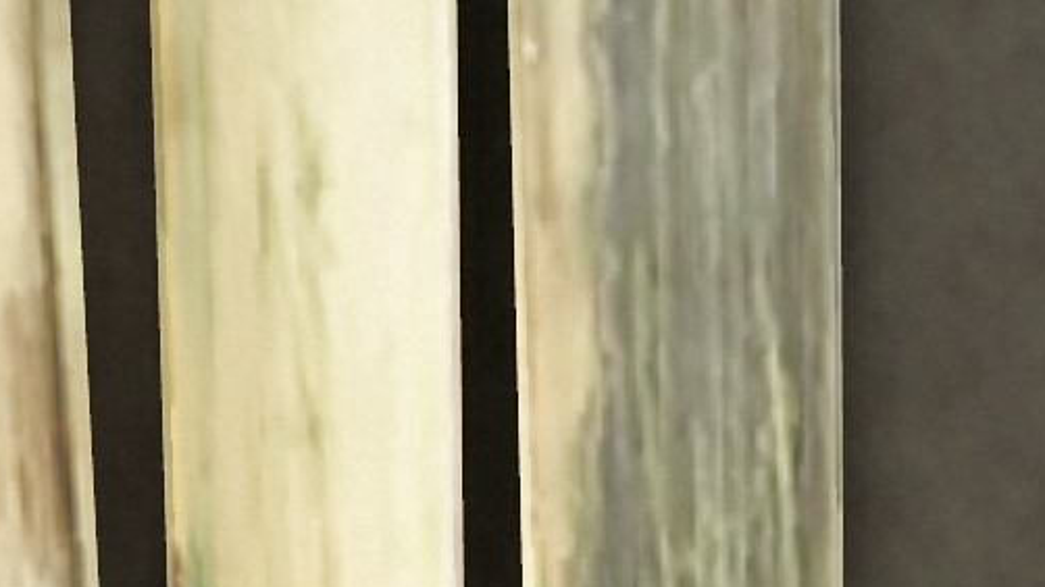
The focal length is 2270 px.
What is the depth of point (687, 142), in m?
0.26
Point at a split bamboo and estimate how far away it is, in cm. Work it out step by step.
Pixel: (327, 254)
Opposite edges: (162, 401), (461, 397)
Apparent span = √((461 − 162)² + (401 − 397)²) = 299 px
Real span ≈ 3.6 cm
Depth = focal length × real span / apparent span = 2270 × 3.6 / 299 = 27.3 cm
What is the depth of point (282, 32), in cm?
26.2
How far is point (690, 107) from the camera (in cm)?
26.4
